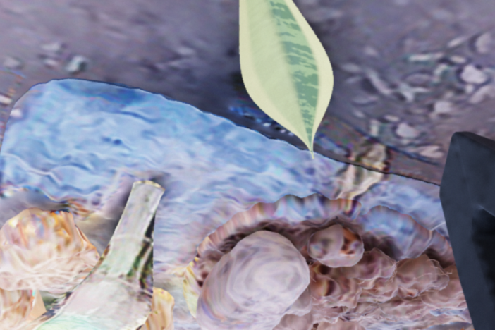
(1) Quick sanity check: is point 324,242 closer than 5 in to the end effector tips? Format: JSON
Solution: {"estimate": false}
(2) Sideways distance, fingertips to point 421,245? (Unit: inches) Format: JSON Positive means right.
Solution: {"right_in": 4.9}
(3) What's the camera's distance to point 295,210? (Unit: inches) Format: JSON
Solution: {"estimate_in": 14.1}
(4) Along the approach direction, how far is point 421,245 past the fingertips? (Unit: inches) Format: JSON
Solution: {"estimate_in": 7.4}
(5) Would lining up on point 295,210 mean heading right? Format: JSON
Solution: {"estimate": true}
